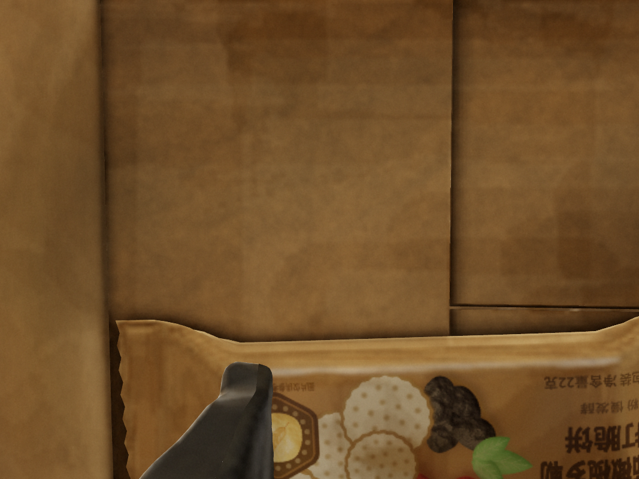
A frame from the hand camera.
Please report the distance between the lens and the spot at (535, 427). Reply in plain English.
The spot at (535, 427) lies at roughly 180mm from the camera.
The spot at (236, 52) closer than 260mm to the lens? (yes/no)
yes
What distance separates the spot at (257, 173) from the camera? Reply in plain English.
Measured from the camera, the spot at (257, 173) is 195mm away.
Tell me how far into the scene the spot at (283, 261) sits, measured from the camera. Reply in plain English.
The spot at (283, 261) has a depth from the camera of 197mm.
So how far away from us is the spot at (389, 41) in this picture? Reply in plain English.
The spot at (389, 41) sits 189mm from the camera.
